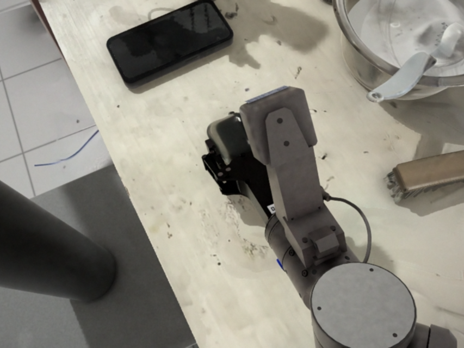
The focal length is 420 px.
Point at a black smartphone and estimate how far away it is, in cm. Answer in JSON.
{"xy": [210, 32], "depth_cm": 57.7}
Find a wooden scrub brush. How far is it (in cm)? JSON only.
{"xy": [435, 176], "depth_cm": 46.2}
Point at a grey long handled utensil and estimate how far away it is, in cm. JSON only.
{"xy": [445, 54], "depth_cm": 51.6}
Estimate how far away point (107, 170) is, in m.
1.072
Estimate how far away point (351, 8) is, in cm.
56.2
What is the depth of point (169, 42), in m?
0.576
